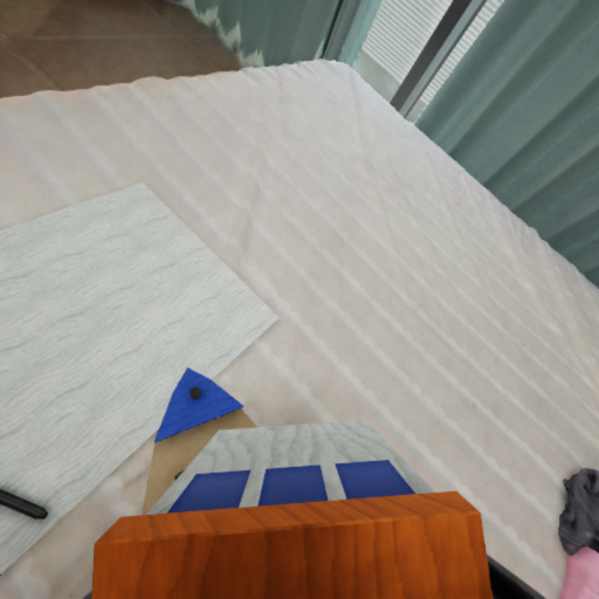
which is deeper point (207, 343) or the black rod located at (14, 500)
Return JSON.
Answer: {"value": "point (207, 343)"}
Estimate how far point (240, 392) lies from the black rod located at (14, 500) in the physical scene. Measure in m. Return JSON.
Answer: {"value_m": 0.226}
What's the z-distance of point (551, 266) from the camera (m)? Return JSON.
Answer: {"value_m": 0.906}
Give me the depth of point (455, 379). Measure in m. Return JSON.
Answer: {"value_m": 0.537}
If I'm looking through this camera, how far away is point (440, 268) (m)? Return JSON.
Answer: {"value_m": 0.683}
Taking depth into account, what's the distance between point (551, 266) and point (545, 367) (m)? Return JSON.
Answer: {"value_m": 0.441}
